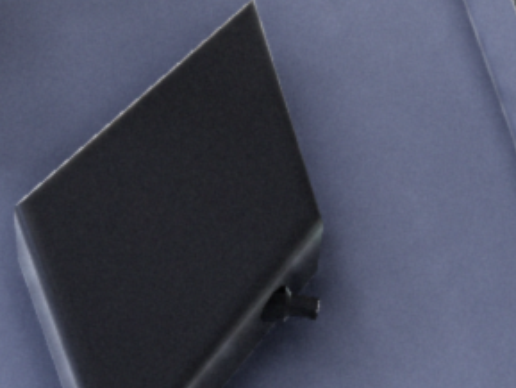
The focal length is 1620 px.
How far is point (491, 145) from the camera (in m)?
0.506
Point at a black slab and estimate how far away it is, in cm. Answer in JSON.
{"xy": [100, 254], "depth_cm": 42.3}
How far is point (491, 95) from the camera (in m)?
0.521
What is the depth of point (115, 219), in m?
0.432
